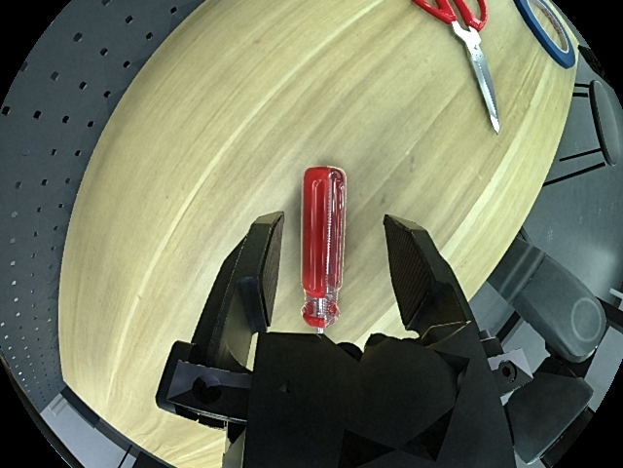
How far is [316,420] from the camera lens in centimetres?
2.0

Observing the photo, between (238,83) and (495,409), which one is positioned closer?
(495,409)

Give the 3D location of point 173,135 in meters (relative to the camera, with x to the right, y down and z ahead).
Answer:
(-0.085, -0.061, 0.116)

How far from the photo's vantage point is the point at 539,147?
11.8cm

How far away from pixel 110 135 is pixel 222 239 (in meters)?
0.123

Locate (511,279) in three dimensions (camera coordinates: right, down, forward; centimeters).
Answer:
(27.7, 6.3, 23.1)

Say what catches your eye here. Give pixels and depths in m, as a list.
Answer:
- red handled scissors (481, 70): 0.101 m
- red screwdriver (320, 272): 0.111 m

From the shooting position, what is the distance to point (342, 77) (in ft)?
0.366

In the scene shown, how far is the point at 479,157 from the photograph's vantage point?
4.76 inches

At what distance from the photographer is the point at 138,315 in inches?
5.56

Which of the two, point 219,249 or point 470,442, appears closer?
point 470,442

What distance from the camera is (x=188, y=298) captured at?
0.138 m

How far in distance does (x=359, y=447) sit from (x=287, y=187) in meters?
0.119

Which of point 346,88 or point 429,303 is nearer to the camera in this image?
point 429,303

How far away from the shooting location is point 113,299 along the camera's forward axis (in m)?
0.139

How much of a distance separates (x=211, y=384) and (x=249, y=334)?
35 millimetres

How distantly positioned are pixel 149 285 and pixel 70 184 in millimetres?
112

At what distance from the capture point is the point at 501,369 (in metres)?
0.031
